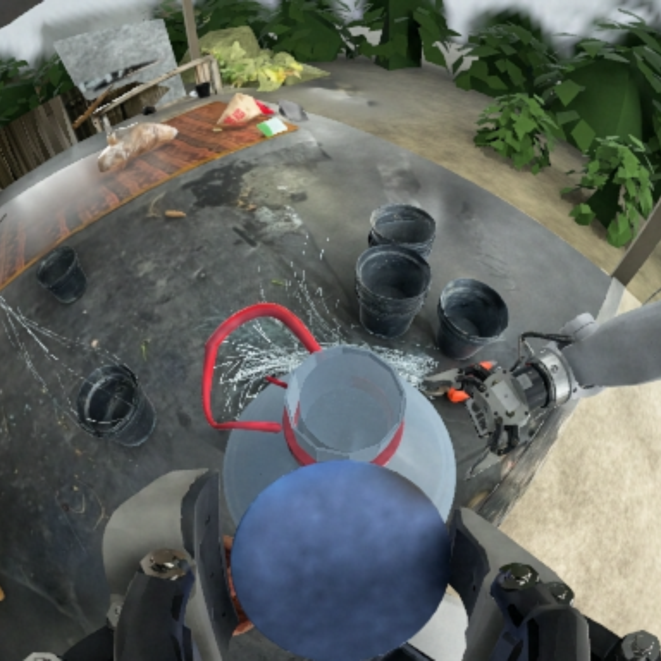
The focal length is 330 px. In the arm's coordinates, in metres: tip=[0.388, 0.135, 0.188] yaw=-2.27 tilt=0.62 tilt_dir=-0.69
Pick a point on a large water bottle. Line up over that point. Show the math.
Large water bottle: pixel (376, 413)
Where the gripper would land: (333, 526)
Gap right in the picture ~ 0.019 m
Gap up in the picture ~ 0.052 m
Picture right, in the arm's axes = (cos(yaw), sin(yaw)) = (cos(-2.27), sin(-2.27)) = (-0.644, -0.765)
Picture up, in the arm's axes = (-sin(yaw), cos(yaw)) = (0.765, -0.644)
Move = gap right * picture right + gap up * picture up = 0.019 * (-0.644, -0.765) + 0.052 * (0.765, -0.644) = (0.028, -0.048) m
New position = tip + move = (0.388, 0.135) + (0.028, -0.048) = (0.416, 0.087) m
Length of the move = sqrt(0.028**2 + (-0.048)**2) = 0.056 m
Lined up already (within 0.02 m)? 0.056 >= 0.02, so no
